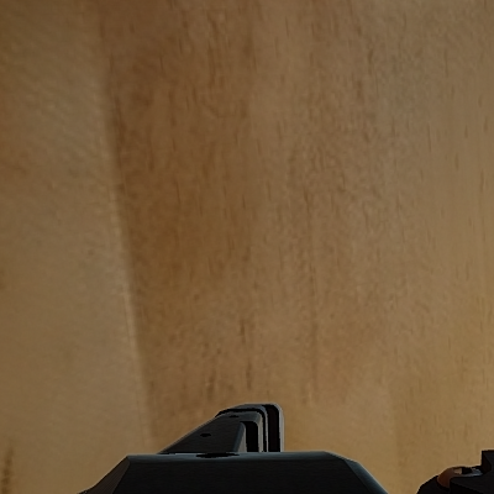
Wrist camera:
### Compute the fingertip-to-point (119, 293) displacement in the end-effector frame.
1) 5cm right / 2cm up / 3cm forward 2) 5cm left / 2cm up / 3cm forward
2

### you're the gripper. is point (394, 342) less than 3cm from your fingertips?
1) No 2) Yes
1

